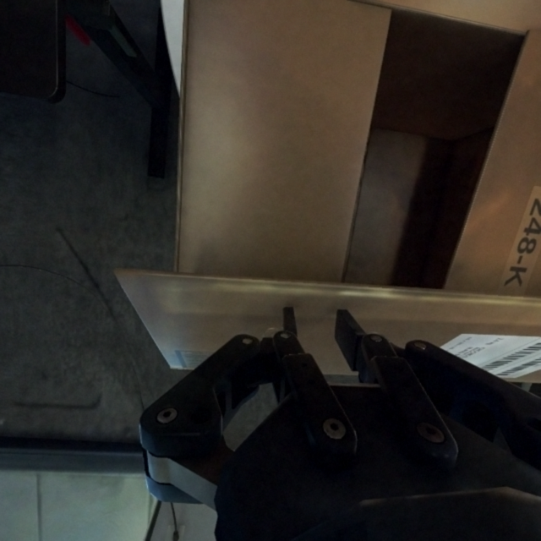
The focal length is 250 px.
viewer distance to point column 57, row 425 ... 134.4 centimetres.
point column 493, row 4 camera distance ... 21.5 centimetres.
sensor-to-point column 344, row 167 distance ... 24.0 centimetres.
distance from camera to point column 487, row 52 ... 25.3 centimetres.
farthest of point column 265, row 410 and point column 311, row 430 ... Point column 265, row 410.
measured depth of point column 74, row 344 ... 125.7 centimetres.
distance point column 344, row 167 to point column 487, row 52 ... 19.3 centimetres.
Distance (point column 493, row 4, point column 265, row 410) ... 161.9 centimetres.
